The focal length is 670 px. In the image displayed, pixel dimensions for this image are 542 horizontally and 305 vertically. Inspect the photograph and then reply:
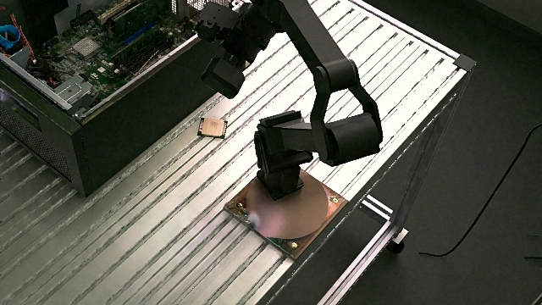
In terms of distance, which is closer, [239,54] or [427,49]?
[239,54]

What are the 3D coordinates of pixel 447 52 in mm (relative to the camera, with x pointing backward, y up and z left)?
(-1466, 219, -389)

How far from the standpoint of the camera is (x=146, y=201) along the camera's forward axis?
3.831 ft

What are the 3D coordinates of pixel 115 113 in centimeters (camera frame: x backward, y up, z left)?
(-109.1, 6.3, 25.5)

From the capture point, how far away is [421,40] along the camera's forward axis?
1.497 meters

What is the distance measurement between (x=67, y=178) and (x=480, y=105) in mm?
1757

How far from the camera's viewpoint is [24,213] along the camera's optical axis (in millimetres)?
1134

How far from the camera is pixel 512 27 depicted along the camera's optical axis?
8.885 feet

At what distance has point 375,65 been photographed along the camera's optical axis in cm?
142.2

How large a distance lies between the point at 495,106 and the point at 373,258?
95.8cm

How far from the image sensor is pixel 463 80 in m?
1.451

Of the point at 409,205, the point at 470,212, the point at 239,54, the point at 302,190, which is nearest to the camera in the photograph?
the point at 239,54

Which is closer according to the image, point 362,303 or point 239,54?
point 239,54

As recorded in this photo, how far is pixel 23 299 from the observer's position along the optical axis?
1.039m

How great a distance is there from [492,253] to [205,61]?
128.3 cm

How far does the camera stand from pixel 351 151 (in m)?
0.846

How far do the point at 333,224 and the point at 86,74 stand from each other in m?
0.564
